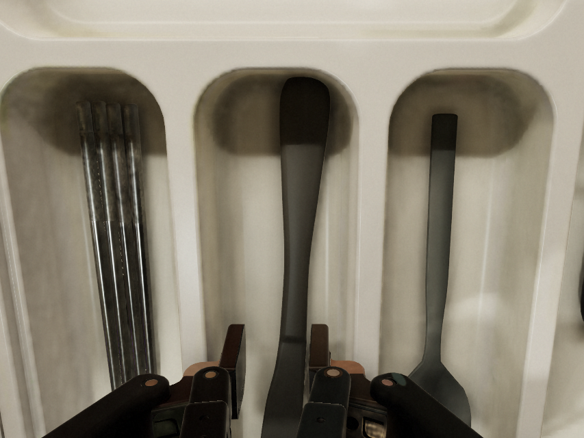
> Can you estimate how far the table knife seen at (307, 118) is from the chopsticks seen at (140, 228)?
~0.082 metres
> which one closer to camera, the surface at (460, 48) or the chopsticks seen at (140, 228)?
The surface at (460, 48)
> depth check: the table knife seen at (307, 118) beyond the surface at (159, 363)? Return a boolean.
False
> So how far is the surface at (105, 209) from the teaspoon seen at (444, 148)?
~0.139 metres
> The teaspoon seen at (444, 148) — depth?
~0.204 metres
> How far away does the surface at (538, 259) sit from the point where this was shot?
~0.183 metres
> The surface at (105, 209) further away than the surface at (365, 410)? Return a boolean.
True
